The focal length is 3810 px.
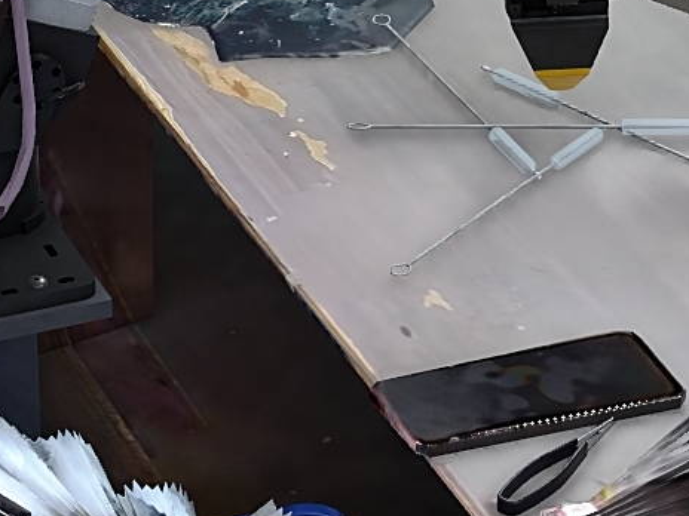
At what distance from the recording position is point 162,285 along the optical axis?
3.552 meters

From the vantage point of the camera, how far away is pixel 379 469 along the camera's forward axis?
3294 millimetres

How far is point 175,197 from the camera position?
3.693 meters

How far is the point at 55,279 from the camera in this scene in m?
2.217

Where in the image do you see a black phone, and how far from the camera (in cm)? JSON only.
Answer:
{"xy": [569, 401], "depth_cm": 213.4}

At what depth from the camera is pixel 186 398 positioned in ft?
11.114

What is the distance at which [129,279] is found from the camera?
3.464 meters

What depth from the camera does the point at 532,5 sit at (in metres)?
2.344

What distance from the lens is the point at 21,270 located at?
87.59 inches
